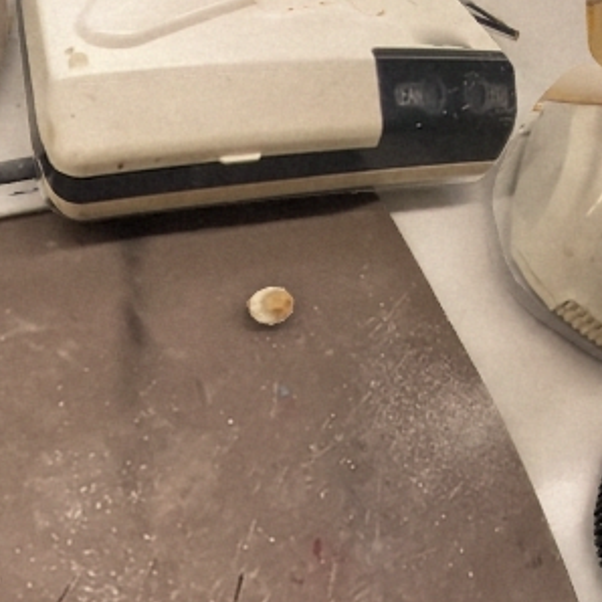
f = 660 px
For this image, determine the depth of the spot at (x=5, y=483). 0.189 m
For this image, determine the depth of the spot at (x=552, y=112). 0.300 m
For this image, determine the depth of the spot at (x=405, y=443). 0.235 m
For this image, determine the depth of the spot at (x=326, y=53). 0.236 m
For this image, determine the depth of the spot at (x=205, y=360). 0.232 m
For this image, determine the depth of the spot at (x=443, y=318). 0.270 m
